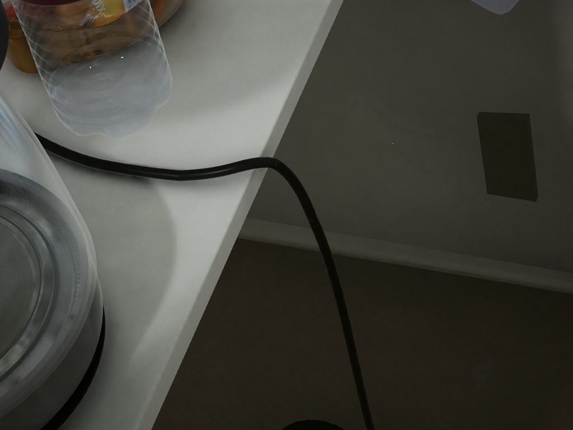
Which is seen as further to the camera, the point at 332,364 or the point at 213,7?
the point at 332,364

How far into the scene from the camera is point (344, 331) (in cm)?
82.8

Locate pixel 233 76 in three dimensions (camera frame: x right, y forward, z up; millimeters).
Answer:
(-27, 755, 71)

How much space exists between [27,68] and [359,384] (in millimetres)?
271

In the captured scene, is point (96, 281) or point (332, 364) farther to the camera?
point (332, 364)

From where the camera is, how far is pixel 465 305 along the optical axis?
1555 mm

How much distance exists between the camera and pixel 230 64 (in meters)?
0.76

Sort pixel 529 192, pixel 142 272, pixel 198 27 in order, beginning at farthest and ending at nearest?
1. pixel 529 192
2. pixel 198 27
3. pixel 142 272

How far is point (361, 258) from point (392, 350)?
127mm

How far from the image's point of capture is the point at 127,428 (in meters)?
0.63

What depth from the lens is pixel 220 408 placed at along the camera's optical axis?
59.80 inches

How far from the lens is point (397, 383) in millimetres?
1505

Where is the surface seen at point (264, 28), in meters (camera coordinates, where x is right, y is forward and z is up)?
(-0.012, 0.775, 0.098)

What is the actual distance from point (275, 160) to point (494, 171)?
76.3 centimetres

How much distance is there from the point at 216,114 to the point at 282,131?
0.03 metres

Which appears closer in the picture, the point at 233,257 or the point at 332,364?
the point at 332,364

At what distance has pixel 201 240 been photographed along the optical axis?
688mm

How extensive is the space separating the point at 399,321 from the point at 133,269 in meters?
0.90

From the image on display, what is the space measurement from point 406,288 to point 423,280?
0.069 ft

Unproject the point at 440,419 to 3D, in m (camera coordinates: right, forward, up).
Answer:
(0.154, 1.470, -0.205)

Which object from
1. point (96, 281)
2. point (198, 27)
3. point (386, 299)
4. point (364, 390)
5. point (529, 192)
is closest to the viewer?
point (96, 281)

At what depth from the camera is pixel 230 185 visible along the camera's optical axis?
0.71 m

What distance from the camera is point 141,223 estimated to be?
0.70 m
